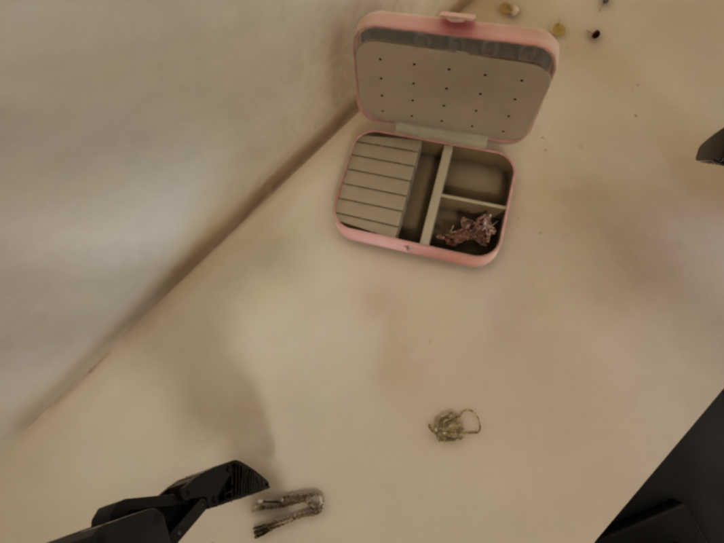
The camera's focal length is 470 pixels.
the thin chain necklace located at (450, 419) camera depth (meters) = 0.414
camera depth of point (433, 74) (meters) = 0.385
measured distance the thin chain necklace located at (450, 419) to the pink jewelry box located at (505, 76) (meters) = 0.286
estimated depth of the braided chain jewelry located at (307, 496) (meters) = 0.406
